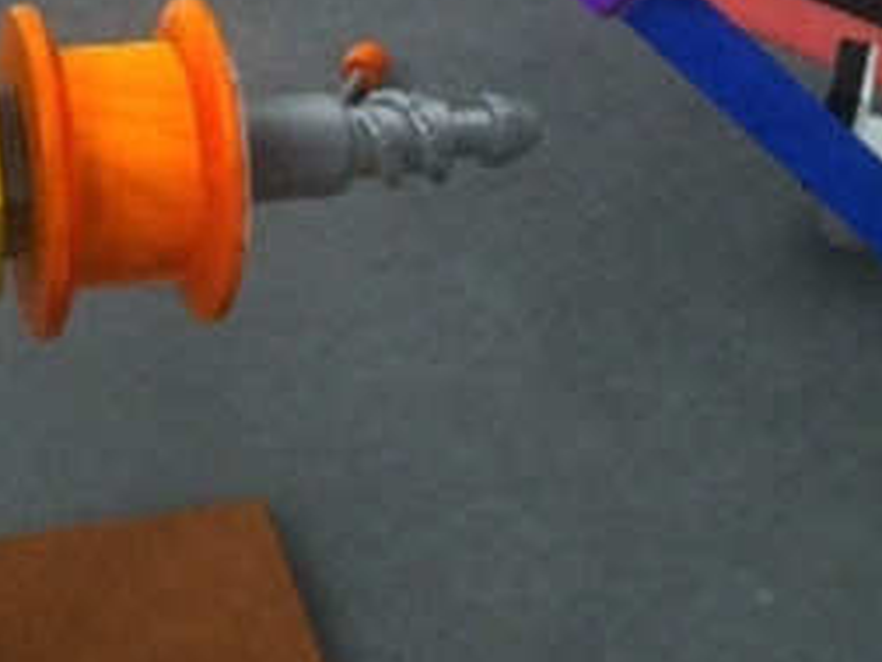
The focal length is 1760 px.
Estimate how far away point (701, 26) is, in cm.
28.4
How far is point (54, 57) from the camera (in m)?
0.16
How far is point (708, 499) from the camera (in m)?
0.36
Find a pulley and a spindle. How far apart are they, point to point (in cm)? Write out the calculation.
Pulley: at (106, 180), depth ≈ 16.4 cm
Spindle: at (281, 141), depth ≈ 17.4 cm
Offset in the image plane ≈ 1.7 cm
Depth offset = 17.4 - 16.4 = 1.0 cm
Total distance = sqrt(offset in the image plane^2 + depth offset^2) = sqrt(1.7^2 + 1.0^2) = 2.0 cm
